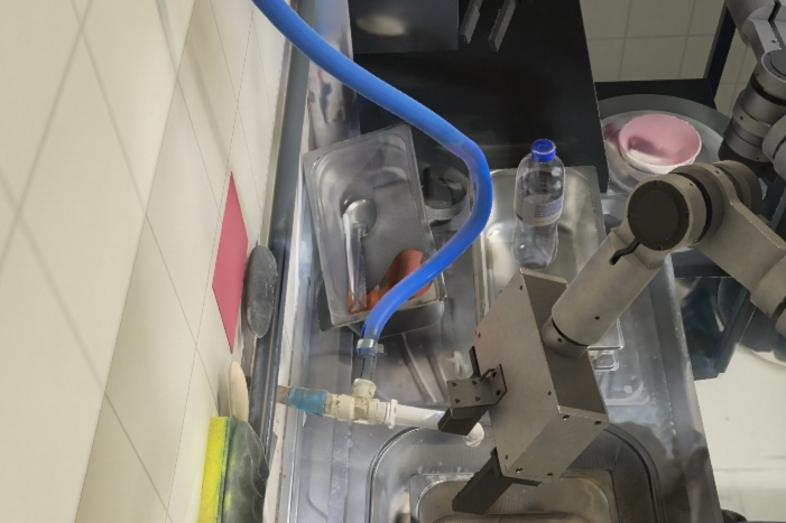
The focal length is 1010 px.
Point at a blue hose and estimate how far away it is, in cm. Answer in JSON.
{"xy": [310, 41], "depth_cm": 84.8}
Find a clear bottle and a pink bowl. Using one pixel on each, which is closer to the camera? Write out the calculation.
Clear bottle: pixel (532, 217), depth ≈ 133.6 cm
Pink bowl: pixel (665, 134), depth ≈ 216.3 cm
Depths: 133.6 < 216.3
Answer: clear bottle
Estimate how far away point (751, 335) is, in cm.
237.2
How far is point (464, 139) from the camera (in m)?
1.00
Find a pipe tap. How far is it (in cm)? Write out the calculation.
Position in the image: (360, 401)
Opposite edges: (357, 422), (368, 352)
Span in the image = sqrt((368 - 357)^2 + (422 - 352)^2) = 71 px
Real span ≈ 7.6 cm
Distance from the camera = focal length * real span / span in the image = 1010 * 7.6 / 71 = 108.1 cm
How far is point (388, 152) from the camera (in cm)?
151.4
